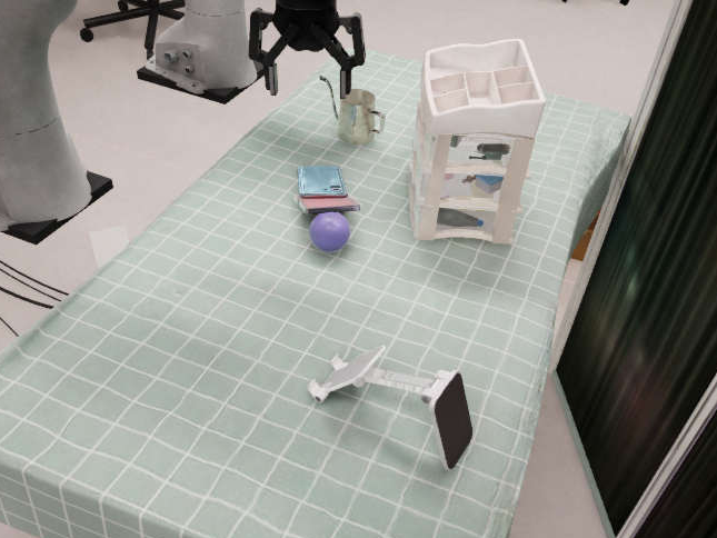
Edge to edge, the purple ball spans 61 mm.
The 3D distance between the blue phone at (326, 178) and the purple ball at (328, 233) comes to 172 mm.
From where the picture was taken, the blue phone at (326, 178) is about 1147 mm away.
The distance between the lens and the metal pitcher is 1260 mm.
